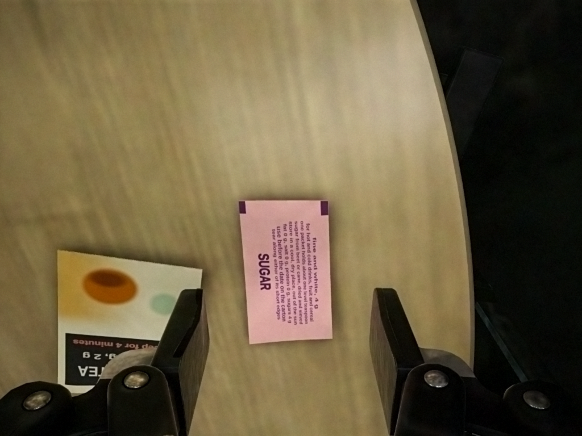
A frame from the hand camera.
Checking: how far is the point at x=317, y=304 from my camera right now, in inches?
~8.0 inches
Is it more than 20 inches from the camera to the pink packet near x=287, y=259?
nope
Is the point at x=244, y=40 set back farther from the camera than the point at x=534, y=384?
yep
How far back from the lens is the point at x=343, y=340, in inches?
~8.5 inches
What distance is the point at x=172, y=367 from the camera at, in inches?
~4.5 inches
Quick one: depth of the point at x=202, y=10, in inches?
~6.5 inches
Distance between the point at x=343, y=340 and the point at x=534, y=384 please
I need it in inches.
~4.6 inches
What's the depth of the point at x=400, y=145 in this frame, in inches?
~7.2 inches
